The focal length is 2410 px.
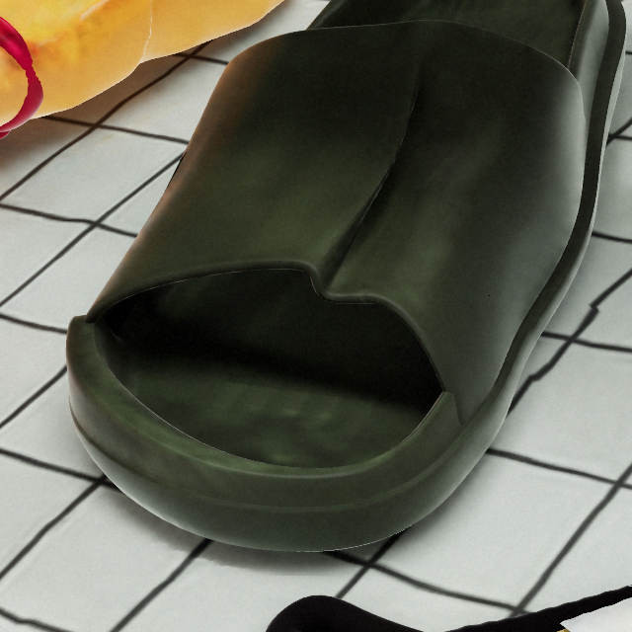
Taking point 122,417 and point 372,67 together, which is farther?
point 372,67

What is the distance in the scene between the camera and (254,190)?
0.569m

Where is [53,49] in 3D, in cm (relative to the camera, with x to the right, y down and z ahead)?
(-7.6, -7.7, 69.7)

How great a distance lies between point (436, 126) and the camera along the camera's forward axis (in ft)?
1.900

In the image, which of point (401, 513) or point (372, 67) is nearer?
point (401, 513)

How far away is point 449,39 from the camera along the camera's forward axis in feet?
1.934

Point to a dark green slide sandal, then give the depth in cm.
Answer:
(433, 235), 55.2 cm

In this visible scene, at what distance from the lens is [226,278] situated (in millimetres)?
619

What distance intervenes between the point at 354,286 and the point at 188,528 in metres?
0.066

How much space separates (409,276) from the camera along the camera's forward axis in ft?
1.779

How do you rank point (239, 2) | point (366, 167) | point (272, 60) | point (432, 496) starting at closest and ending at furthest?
1. point (432, 496)
2. point (366, 167)
3. point (272, 60)
4. point (239, 2)

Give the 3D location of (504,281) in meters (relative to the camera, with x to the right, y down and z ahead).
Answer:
(0.044, -0.008, 0.565)

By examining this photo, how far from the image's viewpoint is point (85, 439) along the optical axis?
55.5 centimetres

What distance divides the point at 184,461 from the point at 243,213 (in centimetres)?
6.9

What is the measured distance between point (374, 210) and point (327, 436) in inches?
2.12

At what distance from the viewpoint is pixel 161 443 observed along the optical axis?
1.733 ft

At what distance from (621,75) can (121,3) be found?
147mm

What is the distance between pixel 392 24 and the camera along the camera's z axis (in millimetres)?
595
